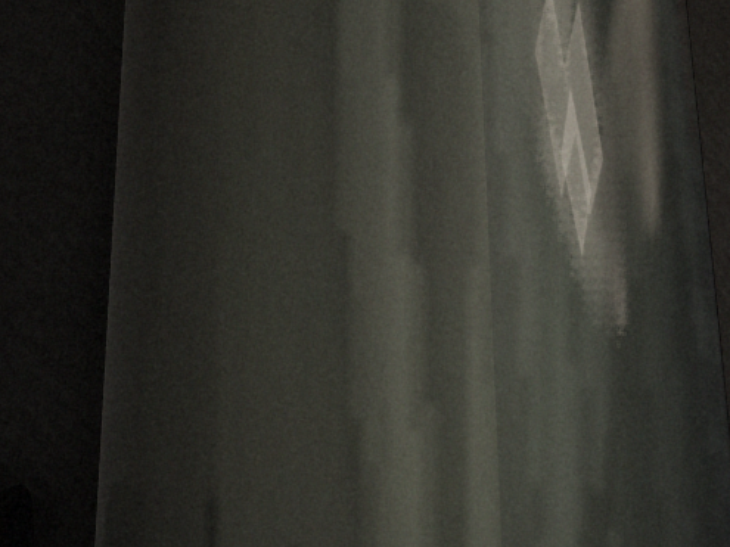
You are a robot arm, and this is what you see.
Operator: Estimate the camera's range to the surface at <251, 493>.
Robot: The depth is 7.4cm.
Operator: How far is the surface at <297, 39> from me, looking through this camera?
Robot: That's 8.1cm.
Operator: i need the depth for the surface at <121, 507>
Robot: Close to 8.4cm.
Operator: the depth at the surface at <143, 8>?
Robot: That's 9.6cm.
